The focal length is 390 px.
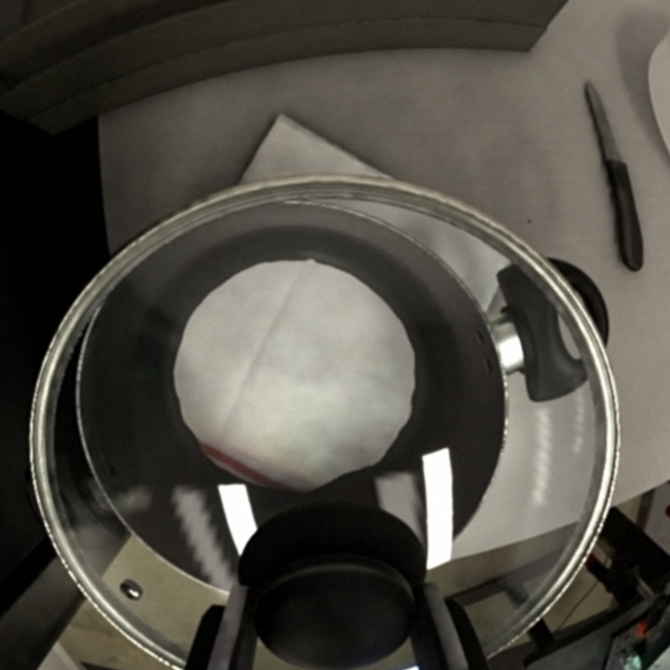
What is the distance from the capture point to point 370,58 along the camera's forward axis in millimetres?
269

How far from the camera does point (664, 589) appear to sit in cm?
29.7

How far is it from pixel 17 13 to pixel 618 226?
0.56 metres

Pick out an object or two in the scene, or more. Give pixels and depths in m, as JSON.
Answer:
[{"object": "grey tray", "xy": [419, 1], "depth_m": 0.202}, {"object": "glass lid", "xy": [304, 376], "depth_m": 0.103}]

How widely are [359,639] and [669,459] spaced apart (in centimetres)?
47.6

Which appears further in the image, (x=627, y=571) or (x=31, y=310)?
(x=627, y=571)

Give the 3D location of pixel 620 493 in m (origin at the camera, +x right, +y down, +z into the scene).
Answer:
(0.325, 0.177, 0.336)

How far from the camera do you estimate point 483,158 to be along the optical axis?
11.19 inches

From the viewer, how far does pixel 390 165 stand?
0.28 meters

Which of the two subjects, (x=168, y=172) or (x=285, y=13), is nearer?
(x=285, y=13)

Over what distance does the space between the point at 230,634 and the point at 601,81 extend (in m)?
0.48

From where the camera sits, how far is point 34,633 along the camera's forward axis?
16.0 centimetres

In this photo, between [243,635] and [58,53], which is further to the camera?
[58,53]

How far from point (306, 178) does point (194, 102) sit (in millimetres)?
244

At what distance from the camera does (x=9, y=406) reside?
0.22 m

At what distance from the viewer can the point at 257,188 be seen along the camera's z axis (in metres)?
0.11

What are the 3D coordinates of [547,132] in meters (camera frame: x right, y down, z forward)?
(0.190, -0.178, 0.281)

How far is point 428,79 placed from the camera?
0.27 m
